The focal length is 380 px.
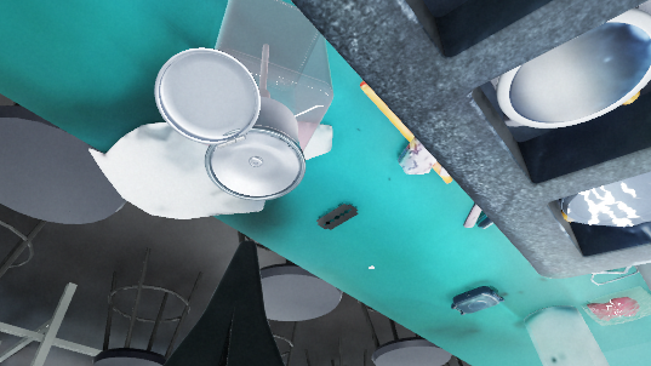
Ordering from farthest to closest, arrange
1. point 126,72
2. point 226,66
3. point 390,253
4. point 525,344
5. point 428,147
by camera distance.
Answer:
point 525,344, point 390,253, point 126,72, point 428,147, point 226,66

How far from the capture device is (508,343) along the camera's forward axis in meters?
0.65

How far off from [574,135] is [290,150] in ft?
0.41

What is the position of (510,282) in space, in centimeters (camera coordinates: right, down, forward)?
(23.1, 12.6, 49.7)

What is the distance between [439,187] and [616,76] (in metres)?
0.21

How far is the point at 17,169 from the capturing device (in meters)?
0.68

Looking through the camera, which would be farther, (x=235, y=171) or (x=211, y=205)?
(x=211, y=205)

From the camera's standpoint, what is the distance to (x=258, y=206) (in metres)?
0.35

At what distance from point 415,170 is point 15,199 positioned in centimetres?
84.1

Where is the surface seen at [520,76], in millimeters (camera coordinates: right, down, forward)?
(71, -39, 145)

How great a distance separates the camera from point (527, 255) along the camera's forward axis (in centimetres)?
22.3

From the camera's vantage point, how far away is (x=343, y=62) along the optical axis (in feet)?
0.84

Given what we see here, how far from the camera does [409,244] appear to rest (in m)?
0.42

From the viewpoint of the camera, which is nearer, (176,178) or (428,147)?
(428,147)

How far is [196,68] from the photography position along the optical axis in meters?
0.13

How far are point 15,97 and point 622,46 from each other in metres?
0.34

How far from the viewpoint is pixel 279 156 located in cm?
15.9
